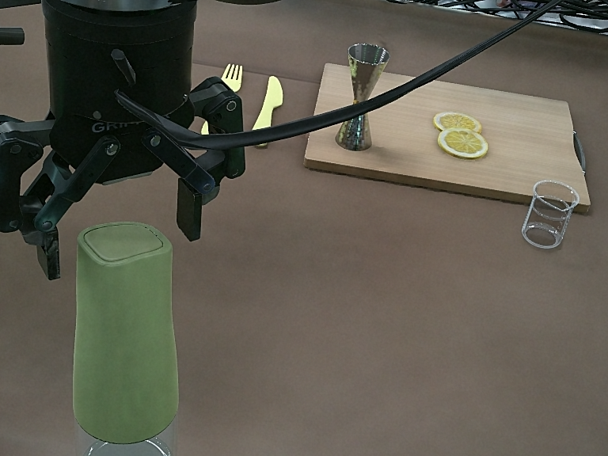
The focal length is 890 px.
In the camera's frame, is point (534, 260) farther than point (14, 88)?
No

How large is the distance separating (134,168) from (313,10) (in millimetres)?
919

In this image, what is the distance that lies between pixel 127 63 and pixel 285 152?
63.6cm

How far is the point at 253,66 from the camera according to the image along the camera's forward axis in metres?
1.205

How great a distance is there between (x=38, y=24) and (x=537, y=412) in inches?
33.45

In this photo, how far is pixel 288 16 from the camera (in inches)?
52.76

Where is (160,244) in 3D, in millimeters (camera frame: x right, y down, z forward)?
(-88, 10, 547)

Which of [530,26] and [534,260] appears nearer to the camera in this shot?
[534,260]

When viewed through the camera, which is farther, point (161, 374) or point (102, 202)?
point (102, 202)

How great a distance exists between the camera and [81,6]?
42.4cm

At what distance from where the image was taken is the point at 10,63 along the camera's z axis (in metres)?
1.138

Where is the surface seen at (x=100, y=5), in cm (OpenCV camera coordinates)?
(-9.3, -10.2, 40.7)

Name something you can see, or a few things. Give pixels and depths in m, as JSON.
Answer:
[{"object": "clear cup", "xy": [547, 216], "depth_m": 0.933}, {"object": "metal jigger", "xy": [366, 66], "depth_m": 0.977}, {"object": "yellow-green fork", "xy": [235, 88], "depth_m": 1.147}, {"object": "yellow-green knife", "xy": [269, 102], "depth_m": 1.125}]

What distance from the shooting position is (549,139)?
1.117 metres

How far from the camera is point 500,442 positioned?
74.6 centimetres

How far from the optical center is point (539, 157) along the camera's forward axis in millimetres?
1082

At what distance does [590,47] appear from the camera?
54.09 inches

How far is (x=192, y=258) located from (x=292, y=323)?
128 millimetres
